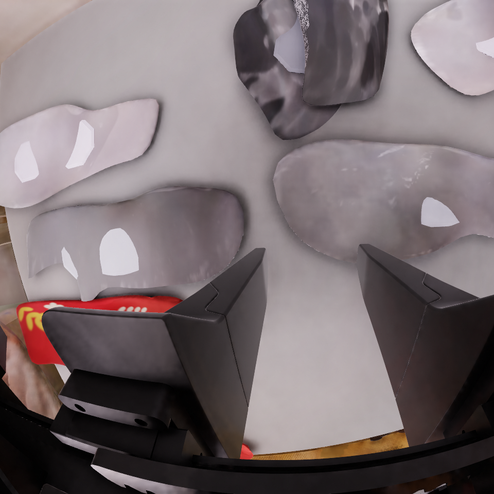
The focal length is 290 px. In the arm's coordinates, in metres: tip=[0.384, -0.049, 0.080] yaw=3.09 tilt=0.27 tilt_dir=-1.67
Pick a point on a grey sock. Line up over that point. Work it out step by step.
Grey sock: pixel (411, 178)
Spot straight below the gripper: (307, 243)
Offset right in the image ≈ 0.055 m
Offset up in the image ≈ 0.032 m
Image right, in the arm's axes = (cos(yaw), sin(yaw)) = (cos(3.09), sin(3.09)) = (-0.999, 0.052)
Image up, in the arm's axes = (-sin(yaw), cos(yaw)) = (-0.052, -0.999)
Move = offset right × image right + offset up × image up = 0.055 × (-0.999, 0.052) + 0.032 × (-0.052, -0.999) = (-0.057, -0.029) m
New position = tip + move = (0.384, -0.049) + (-0.057, -0.029) = (0.327, -0.078) m
Distance to move = √((-0.057)² + (-0.029)²) = 0.064 m
Lined up to begin with (within 0.02 m)? 0.064 ≥ 0.02, so no
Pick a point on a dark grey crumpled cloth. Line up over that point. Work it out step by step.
Dark grey crumpled cloth: pixel (298, 86)
Spot straight below the gripper: (307, 243)
Offset right in the image ≈ -0.001 m
Offset up in the image ≈ 0.080 m
Image right, in the arm's axes = (cos(yaw), sin(yaw)) = (cos(3.09), sin(3.09)) = (-0.999, 0.052)
Image up, in the arm's axes = (-sin(yaw), cos(yaw)) = (-0.052, -0.999)
Move = offset right × image right + offset up × image up = -0.001 × (-0.999, 0.052) + 0.080 × (-0.052, -0.999) = (-0.003, -0.080) m
New position = tip + move = (0.384, -0.049) + (-0.003, -0.080) = (0.381, -0.129) m
Distance to move = √((-0.003)² + (-0.080)²) = 0.080 m
Lined up to begin with (within 0.02 m)? 0.080 ≥ 0.02, so no
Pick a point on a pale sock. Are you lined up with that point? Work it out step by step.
Pale sock: pixel (463, 29)
Spot straight below the gripper: (307, 243)
Offset right in the image ≈ 0.101 m
Offset up in the image ≈ 0.127 m
Image right, in the arm's axes = (cos(yaw), sin(yaw)) = (cos(3.09), sin(3.09)) = (-0.999, 0.052)
Image up, in the arm's axes = (-sin(yaw), cos(yaw)) = (-0.052, -0.999)
Move = offset right × image right + offset up × image up = 0.101 × (-0.999, 0.052) + 0.127 × (-0.052, -0.999) = (-0.108, -0.122) m
New position = tip + move = (0.384, -0.049) + (-0.108, -0.122) = (0.276, -0.171) m
Distance to move = √((-0.108)² + (-0.122)²) = 0.163 m
Lined up (within 0.02 m)? 0.163 ≥ 0.02, so no
